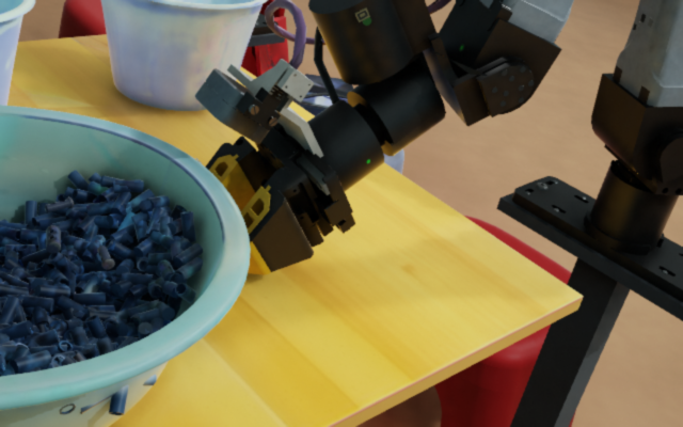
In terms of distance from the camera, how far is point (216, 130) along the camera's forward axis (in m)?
0.789

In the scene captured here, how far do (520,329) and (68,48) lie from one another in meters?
0.576

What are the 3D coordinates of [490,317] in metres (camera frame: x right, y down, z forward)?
(0.111, 0.077, 0.611)

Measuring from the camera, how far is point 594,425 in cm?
128.4

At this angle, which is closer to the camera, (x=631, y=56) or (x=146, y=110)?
(x=631, y=56)

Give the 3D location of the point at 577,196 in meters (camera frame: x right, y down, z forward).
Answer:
(0.226, -0.016, 0.786)

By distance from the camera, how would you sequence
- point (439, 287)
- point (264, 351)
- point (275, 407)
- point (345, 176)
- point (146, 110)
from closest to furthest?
point (275, 407) → point (264, 351) → point (345, 176) → point (439, 287) → point (146, 110)

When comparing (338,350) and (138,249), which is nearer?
(138,249)

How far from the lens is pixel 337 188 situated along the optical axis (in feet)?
1.791

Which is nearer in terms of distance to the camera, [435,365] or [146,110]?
[435,365]

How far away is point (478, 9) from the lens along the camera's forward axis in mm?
581

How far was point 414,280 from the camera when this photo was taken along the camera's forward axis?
635mm

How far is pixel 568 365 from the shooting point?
0.788m

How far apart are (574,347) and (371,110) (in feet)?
1.126

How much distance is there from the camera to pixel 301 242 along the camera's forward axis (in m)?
0.565

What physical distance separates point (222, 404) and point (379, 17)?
0.866ft

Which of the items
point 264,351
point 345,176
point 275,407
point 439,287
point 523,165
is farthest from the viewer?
point 523,165

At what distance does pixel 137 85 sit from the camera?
794mm

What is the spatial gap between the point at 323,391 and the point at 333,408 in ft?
0.049

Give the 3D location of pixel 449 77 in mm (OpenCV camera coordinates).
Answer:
(75, -95, 573)

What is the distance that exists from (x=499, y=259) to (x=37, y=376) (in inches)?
16.64

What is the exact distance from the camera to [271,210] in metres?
0.540

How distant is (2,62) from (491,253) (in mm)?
428
